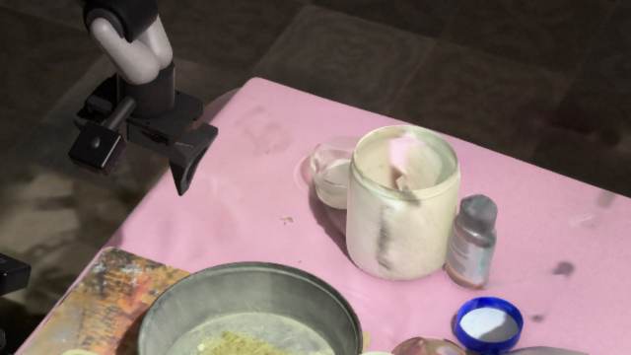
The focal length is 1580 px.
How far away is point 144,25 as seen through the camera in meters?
1.525

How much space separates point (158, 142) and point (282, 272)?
0.225m

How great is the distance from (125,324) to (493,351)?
1.304ft

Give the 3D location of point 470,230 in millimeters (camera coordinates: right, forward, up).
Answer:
(169, 1723, -58)

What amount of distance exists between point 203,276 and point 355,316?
173 mm

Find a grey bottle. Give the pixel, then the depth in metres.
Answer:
(475, 271), 1.751 metres

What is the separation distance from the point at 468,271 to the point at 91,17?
521 millimetres

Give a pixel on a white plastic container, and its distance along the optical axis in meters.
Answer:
(410, 179), 1.823 meters

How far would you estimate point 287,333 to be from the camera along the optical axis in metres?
1.702

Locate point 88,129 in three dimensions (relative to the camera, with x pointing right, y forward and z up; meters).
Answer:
(-0.220, 1.528, 0.046)

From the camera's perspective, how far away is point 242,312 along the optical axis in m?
1.725

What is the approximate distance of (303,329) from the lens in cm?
170.7

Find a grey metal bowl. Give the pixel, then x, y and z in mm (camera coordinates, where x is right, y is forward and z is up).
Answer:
[213, 301], at (-111, 1711, -134)

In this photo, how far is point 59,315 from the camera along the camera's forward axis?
5.644 ft

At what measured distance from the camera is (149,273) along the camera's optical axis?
1773mm

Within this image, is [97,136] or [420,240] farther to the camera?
[420,240]

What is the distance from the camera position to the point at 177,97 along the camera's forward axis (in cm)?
159.9

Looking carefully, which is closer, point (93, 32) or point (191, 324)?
point (93, 32)

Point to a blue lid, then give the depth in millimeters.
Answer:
(491, 325), 1722 millimeters

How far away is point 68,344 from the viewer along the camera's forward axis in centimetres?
168.7

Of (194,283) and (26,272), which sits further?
(194,283)
